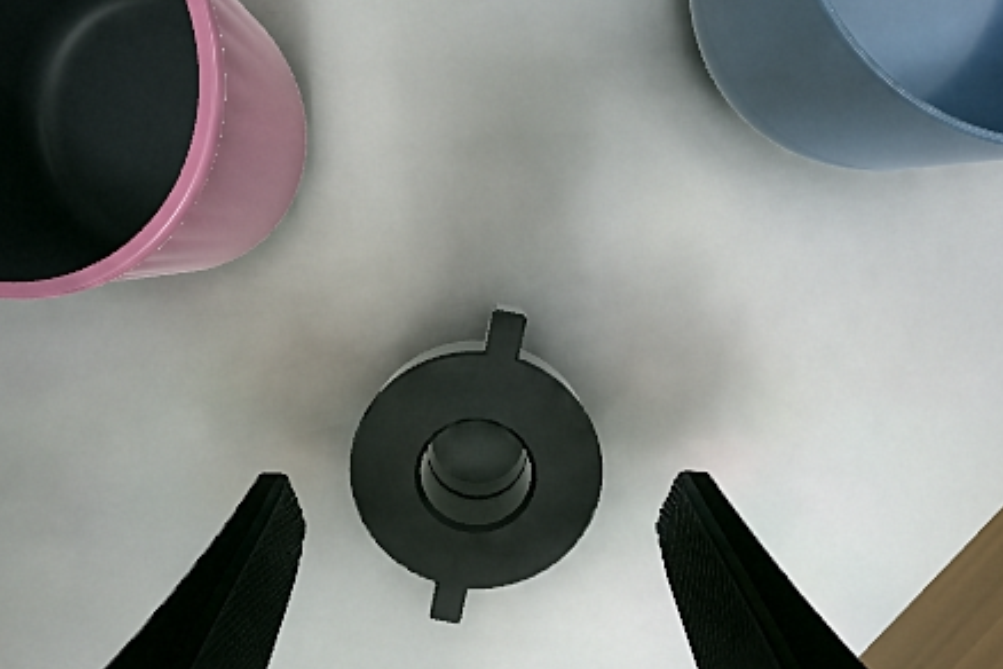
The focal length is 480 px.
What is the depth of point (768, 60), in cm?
10.1
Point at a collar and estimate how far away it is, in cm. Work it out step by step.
Pixel: (390, 500)
Edge pixels: (371, 536), (577, 398)
Size in pixels = √((577 - 371)² + (536 - 398)²) = 248 px
Real size ≈ 6.7 cm
Distance = focal length × real size / size in pixels = 480 × 6.7 / 248 = 13.0 cm
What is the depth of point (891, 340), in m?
0.147
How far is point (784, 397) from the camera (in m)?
0.150
